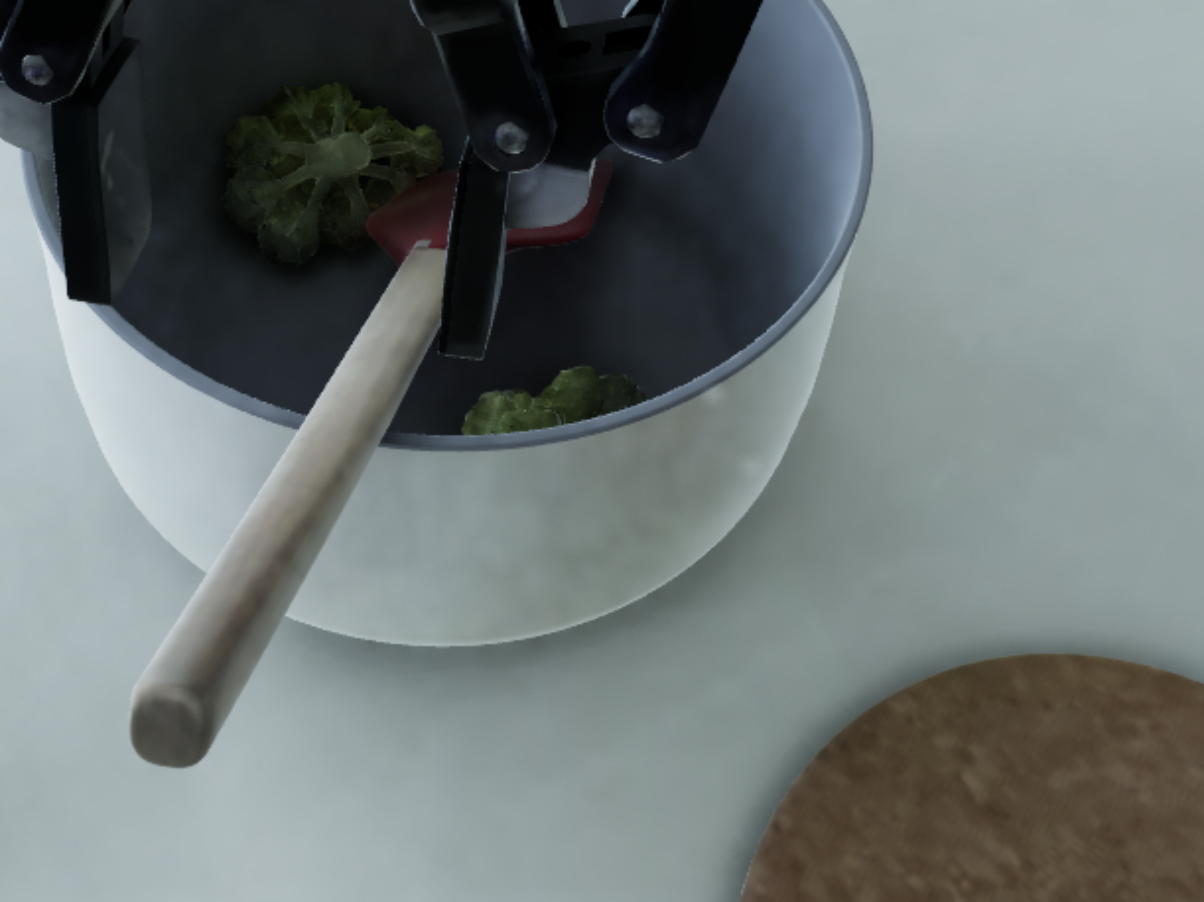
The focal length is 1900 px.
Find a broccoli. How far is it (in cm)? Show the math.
Location: (300, 146)
Edges: (252, 232), (373, 108)
Apparent size = √((373 − 252)² + (232 − 108)²) = 173 px
True size ≈ 5.2 cm
Depth = focal length × true size ÷ apparent size = 1900 × 5.2 ÷ 173 = 57.1 cm
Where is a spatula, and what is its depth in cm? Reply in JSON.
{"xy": [227, 599], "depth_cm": 28.9}
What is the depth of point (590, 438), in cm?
39.2
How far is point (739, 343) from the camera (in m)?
0.538
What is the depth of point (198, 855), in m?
0.449
